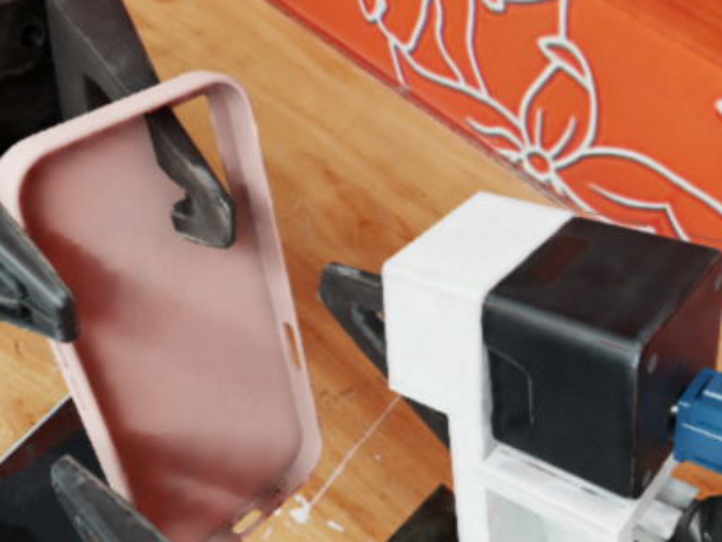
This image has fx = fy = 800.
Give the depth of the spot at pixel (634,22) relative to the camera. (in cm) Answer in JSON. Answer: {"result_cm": 61.1}
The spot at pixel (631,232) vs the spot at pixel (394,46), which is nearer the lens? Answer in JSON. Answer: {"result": "spot at pixel (631,232)"}
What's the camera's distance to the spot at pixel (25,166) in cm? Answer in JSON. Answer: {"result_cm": 18.0}
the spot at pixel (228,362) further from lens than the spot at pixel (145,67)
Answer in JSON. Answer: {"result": true}
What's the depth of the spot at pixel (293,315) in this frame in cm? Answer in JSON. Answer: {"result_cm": 26.1}
